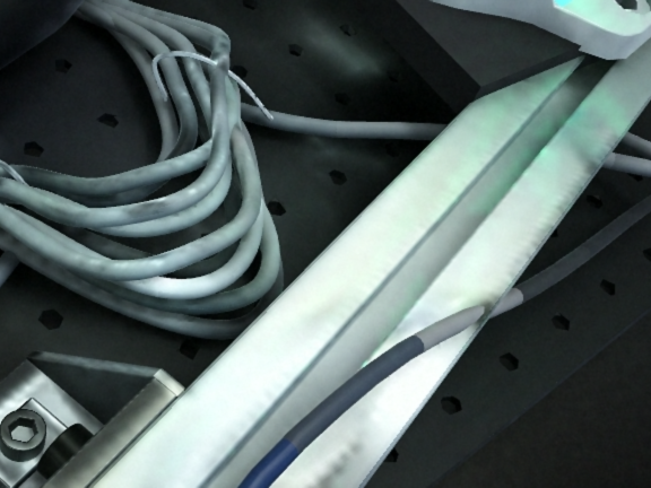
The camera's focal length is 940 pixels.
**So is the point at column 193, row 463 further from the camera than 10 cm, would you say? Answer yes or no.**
yes

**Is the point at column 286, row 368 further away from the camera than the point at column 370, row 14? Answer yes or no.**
no

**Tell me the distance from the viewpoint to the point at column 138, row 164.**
27 cm

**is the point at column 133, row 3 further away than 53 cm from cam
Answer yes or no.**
no

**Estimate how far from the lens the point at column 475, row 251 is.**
24 cm

